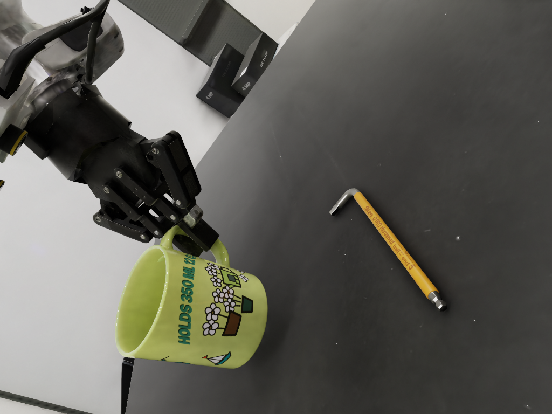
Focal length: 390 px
As the crow flies, the yellow green cup at (195, 329) to the allen key at (389, 236) is 157 millimetres.
The distance from the camera to pixel (297, 377) comes out to 305 millimetres.
The segment joining pixel (156, 195) and pixel (484, 21) has a length of 315 millimetres.
Of pixel (156, 195) and the yellow green cup at (195, 329), the lower depth value goes to the yellow green cup at (195, 329).
Looking through the camera, the allen key at (389, 236) is about 287 millimetres away.
